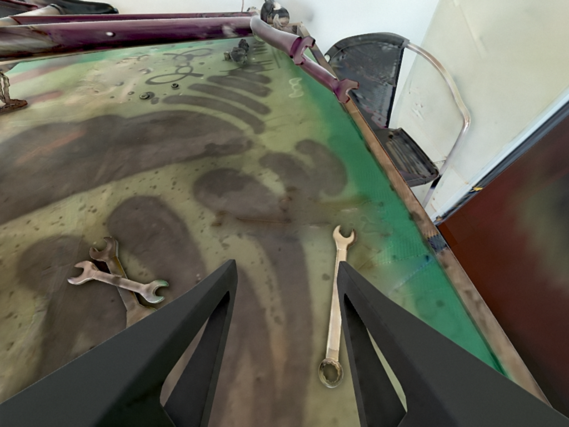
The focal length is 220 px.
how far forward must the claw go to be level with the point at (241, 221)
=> ~0.195 m
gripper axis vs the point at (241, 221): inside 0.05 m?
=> no
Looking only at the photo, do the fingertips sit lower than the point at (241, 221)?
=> yes
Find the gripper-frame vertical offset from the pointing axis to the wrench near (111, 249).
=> down by 0.115 m
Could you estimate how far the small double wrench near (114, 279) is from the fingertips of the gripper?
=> ~0.280 m
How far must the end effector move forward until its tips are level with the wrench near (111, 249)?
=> ~0.149 m
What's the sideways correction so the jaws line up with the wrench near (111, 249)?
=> left by 0.247 m
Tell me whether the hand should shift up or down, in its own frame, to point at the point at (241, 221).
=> down
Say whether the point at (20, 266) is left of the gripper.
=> yes
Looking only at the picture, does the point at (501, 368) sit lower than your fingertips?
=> yes
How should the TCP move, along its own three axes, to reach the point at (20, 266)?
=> left by 0.374 m, down by 0.136 m, forward by 0.134 m
